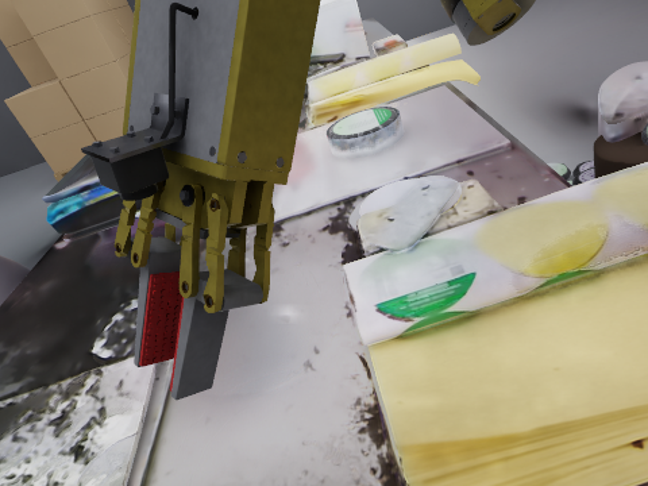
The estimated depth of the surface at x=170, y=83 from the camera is 8 inches.
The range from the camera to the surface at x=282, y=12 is 8 inches.
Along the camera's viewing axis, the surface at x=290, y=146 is 9 inches out.
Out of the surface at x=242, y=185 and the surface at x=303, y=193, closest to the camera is the surface at x=242, y=185.
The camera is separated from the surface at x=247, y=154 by 8 inches.
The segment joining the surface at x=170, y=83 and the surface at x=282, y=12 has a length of 2 inches.
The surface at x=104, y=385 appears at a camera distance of 27 inches.
